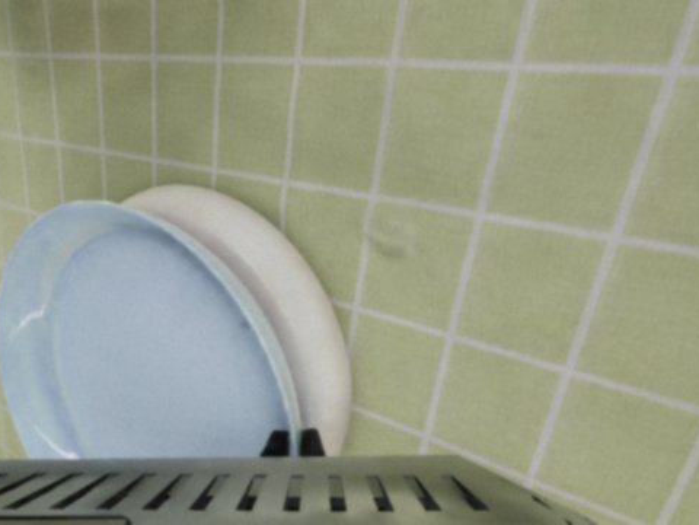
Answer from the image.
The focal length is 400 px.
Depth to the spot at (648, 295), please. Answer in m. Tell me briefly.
The depth is 0.13 meters.

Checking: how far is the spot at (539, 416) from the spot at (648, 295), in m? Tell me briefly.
Close to 0.05 meters.

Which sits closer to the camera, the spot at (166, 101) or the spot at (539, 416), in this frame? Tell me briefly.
The spot at (539, 416).

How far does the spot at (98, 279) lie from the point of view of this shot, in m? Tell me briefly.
It's 0.18 meters away.

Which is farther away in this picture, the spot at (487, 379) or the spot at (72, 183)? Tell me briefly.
That would be the spot at (72, 183).

